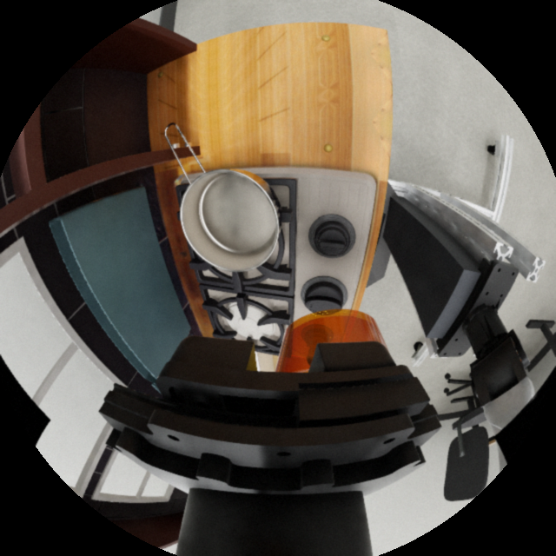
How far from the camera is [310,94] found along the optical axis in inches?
5.54

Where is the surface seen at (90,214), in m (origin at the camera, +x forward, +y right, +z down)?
(0.117, -0.162, -0.055)

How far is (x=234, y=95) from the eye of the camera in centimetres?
15.3

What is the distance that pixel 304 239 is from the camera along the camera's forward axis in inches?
8.83

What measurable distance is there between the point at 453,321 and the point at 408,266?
17.8 centimetres

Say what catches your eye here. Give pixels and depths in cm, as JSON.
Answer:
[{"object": "knob", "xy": [314, 294], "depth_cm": 24.7}]

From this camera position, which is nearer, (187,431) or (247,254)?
(187,431)

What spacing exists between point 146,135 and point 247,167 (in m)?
0.160

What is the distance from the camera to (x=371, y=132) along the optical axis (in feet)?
0.493

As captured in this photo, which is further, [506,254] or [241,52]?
[506,254]

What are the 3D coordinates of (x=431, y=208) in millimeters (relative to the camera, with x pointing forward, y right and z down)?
(372, 368, -168)

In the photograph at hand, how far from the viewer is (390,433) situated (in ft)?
0.079

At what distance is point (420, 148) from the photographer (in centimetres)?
51.2

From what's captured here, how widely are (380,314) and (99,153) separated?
1.180 meters

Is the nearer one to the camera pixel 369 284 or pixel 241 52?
pixel 241 52

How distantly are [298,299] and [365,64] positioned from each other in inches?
11.75

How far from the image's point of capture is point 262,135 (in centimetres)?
17.7

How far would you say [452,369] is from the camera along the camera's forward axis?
1.134 metres
